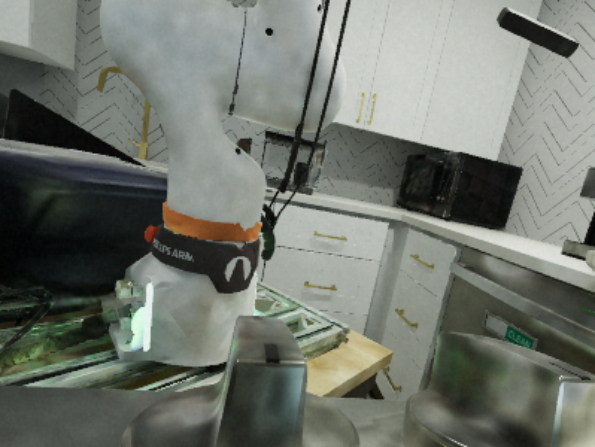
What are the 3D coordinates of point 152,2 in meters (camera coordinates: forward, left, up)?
(0.319, 0.126, 0.195)

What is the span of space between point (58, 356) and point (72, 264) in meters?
0.112

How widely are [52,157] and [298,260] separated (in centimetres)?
109.1

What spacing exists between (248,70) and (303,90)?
2.30 inches

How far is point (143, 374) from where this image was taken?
0.393 m

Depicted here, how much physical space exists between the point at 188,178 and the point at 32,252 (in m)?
0.217

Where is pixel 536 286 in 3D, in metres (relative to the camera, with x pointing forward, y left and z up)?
(0.700, -0.562, -0.149)

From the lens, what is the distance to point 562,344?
0.609 meters

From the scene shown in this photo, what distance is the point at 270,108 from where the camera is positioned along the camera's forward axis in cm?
36.9

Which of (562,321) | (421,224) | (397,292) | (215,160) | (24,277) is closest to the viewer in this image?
(215,160)

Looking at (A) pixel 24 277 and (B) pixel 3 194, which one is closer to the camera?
(B) pixel 3 194

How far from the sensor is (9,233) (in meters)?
0.394

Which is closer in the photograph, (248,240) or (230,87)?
(230,87)

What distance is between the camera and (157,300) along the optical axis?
14.37 inches

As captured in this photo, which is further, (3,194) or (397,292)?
(397,292)

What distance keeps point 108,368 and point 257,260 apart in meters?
0.194

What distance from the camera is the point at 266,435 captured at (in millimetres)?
55

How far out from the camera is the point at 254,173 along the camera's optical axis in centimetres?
37.6

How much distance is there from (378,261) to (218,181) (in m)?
1.260

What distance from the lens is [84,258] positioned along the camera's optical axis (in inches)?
17.70

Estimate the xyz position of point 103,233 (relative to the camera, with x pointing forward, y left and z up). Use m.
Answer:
(0.460, 0.253, -0.015)

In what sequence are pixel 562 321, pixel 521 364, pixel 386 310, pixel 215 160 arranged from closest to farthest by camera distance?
pixel 521 364 → pixel 215 160 → pixel 562 321 → pixel 386 310

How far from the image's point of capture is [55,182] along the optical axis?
0.414 m
